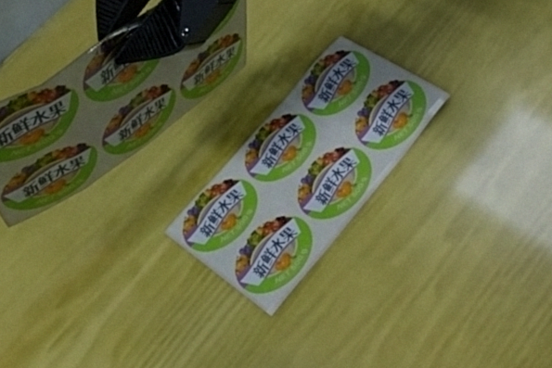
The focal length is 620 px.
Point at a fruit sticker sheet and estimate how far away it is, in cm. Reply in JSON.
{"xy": [254, 239], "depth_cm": 46.0}
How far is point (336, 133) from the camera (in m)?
0.49
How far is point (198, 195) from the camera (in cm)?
48.0
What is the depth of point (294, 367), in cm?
42.3
